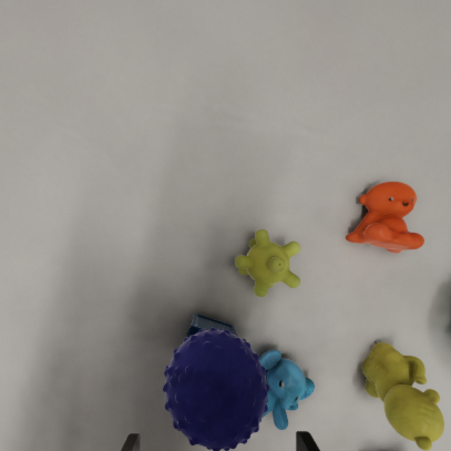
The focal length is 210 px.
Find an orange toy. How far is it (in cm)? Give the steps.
Pixel: (380, 227)
Edges: (382, 248), (399, 181)
Span in pixels = sqrt((399 - 382)^2 + (248 - 181)^2) = 69 px
Physical span ≈ 7.9 cm
Distance = focal length * physical span / span in pixels = 210 * 7.9 / 69 = 24.0 cm
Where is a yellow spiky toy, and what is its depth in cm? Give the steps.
Pixel: (260, 262)
Edges: (267, 231), (267, 291)
Span in pixels = 291 - 231 = 60 px
Physical span ≈ 6.4 cm
Distance = focal length * physical span / span in pixels = 210 * 6.4 / 60 = 22.4 cm
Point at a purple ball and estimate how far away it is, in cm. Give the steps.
Pixel: (218, 364)
Edges: (166, 396), (268, 383)
Span in pixels = sqrt((268 - 166)^2 + (396 - 383)^2) = 103 px
Physical span ≈ 7.7 cm
Distance = focal length * physical span / span in pixels = 210 * 7.7 / 103 = 15.7 cm
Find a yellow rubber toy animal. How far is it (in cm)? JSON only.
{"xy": [424, 429], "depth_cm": 19.2}
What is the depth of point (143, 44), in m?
0.28
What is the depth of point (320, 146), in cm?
27.9
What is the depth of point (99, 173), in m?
0.28
